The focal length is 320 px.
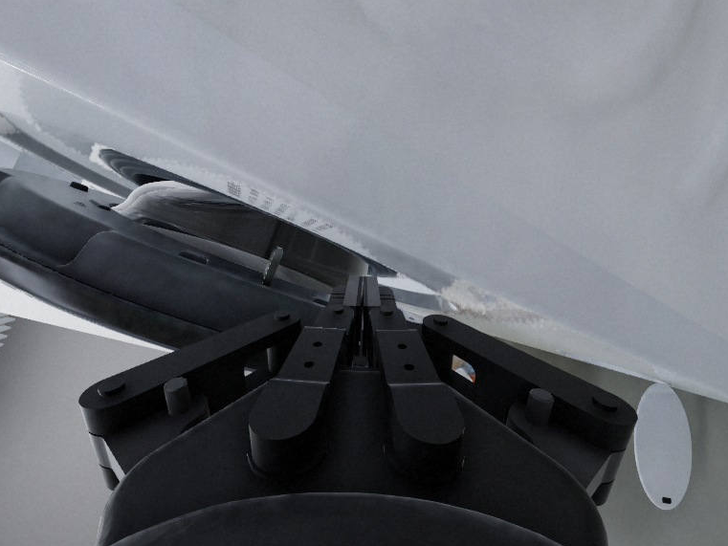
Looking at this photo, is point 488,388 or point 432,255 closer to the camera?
point 488,388

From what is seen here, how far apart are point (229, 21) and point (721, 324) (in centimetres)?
36.4

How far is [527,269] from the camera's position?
163 millimetres

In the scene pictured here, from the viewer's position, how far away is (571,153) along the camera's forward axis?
0.17 metres

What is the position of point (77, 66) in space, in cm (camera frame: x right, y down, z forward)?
(-8.3, -6.0, 9.3)

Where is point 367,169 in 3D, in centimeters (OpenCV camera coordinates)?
(0.2, -4.1, 12.8)

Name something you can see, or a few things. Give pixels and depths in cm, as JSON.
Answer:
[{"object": "washer filter cover", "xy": [660, 437], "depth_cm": 29.4}]

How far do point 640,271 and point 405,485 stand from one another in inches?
8.83

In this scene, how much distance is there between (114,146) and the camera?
14.5 centimetres

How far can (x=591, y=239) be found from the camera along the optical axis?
0.18 meters

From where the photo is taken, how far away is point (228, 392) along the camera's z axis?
91 mm

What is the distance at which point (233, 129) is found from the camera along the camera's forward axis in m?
0.11

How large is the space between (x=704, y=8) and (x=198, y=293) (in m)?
0.38

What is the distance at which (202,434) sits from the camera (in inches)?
2.49

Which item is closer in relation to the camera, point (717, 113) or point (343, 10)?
point (343, 10)

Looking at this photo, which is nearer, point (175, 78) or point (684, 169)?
point (175, 78)

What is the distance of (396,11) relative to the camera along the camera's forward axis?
130 millimetres

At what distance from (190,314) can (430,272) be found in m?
0.12
